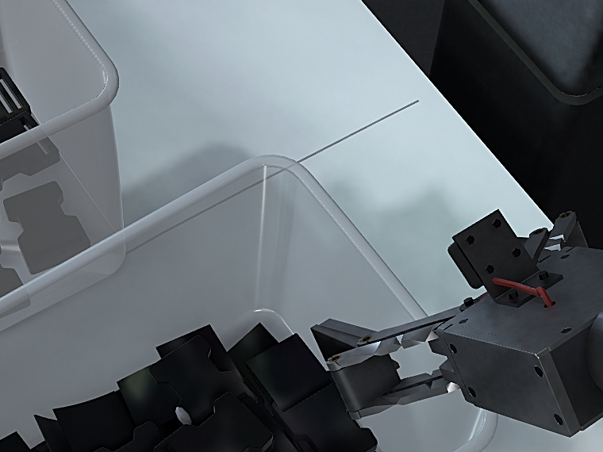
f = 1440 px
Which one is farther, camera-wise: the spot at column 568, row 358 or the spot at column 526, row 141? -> The spot at column 526, row 141
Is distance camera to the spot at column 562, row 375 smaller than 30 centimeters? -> Nope
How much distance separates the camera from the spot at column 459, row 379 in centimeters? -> 65.5 centimeters
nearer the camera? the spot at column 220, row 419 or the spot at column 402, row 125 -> The spot at column 220, row 419
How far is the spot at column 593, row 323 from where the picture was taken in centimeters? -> 58.9 centimeters
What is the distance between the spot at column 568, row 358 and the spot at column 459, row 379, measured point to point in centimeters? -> 8.0 centimeters
